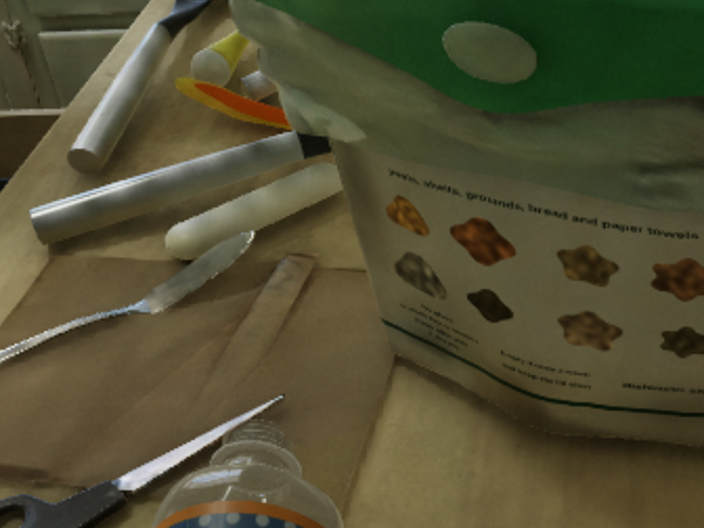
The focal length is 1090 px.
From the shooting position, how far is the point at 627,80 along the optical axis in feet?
1.066

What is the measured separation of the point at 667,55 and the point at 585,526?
0.200 meters

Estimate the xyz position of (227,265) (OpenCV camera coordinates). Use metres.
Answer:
(-0.064, 0.001, 0.581)

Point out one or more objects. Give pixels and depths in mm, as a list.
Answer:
- green white container (627, 95): 327 mm
- black scissors (84, 506): 466 mm

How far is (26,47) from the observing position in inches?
63.18

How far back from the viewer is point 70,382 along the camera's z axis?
1.773ft

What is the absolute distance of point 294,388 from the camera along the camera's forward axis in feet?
1.695

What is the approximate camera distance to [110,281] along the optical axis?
60.6cm

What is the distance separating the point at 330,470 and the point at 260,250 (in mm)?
182

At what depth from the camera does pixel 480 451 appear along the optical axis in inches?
18.49

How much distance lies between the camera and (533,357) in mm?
443

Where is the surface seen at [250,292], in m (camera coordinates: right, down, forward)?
(-0.052, 0.015, 0.582)

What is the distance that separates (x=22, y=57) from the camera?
5.309 ft
